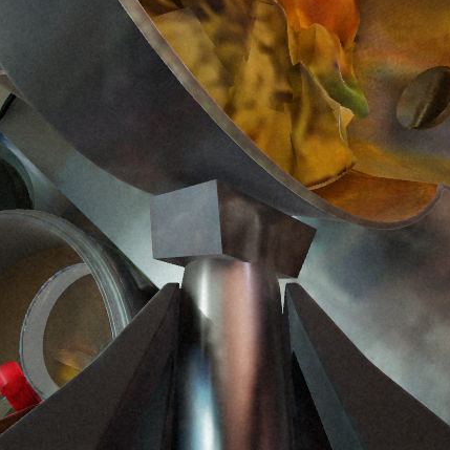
gripper-frame vertical shift to the long metal ladle located at (429, 105)	Up 0.006 m
the long metal ladle located at (429, 105) left-right offset relative to the gripper	Right 0.110 m
TCP to the long metal ladle located at (429, 105) along tool axis	0.146 m
